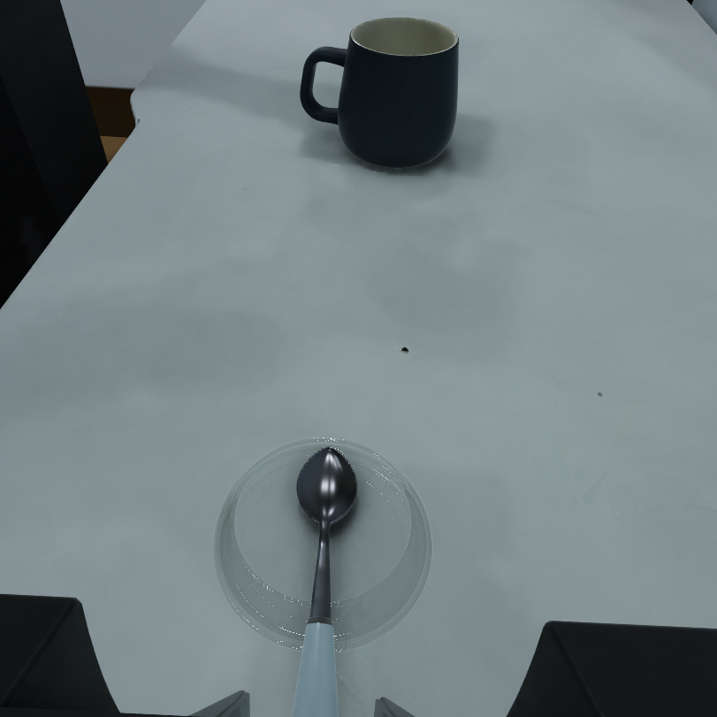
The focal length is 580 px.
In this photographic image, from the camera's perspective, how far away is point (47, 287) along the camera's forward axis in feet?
1.174

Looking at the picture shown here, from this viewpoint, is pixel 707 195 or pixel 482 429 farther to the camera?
pixel 707 195

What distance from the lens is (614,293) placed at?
37.8 cm

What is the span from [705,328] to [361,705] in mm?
292

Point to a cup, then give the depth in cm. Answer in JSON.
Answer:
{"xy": [400, 88], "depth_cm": 42.1}

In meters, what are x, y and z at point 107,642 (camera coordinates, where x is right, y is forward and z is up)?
(-0.098, 0.220, -0.110)

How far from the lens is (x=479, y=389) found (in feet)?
1.042

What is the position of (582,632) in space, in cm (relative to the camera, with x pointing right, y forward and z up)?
(1.8, 4.8, -2.3)

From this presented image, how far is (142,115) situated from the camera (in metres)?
0.522

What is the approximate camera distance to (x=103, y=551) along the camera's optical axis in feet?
0.802

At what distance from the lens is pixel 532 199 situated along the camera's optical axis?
17.71 inches

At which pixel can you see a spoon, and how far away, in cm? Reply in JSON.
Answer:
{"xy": [323, 501], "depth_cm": 26.1}

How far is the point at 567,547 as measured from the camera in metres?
0.258

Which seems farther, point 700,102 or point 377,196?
point 700,102

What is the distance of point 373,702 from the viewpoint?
0.212m

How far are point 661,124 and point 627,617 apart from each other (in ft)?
1.539

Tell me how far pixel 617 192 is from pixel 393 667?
39.1 cm

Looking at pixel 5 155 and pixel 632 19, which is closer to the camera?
pixel 5 155

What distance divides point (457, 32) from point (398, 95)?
0.338 metres
